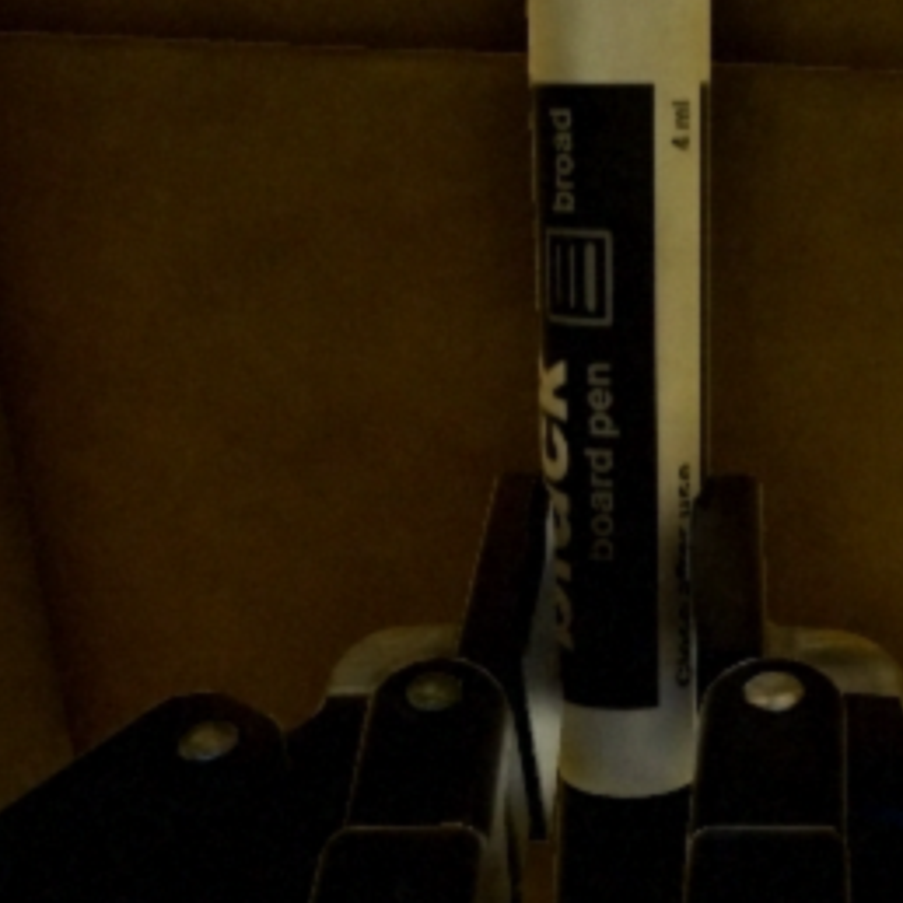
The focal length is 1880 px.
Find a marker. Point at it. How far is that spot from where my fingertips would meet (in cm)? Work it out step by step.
Where the fingertips would meet: pixel (631, 544), depth ≈ 20.5 cm
Marker: pixel (614, 554), depth ≈ 19.1 cm
Forward = object depth − fingertip depth = 19.1 − 20.5 = -1.4 cm
Right of the fingertips ≈ -0.1 cm
Down from the fingertips ≈ 0.0 cm
Distance = √(forward² + right² + down²) = √((-1.4)² + (-0.1)² + 0.0²) = 1.4 cm
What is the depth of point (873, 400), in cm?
22.0
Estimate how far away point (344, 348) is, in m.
0.23
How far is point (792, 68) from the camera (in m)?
0.20
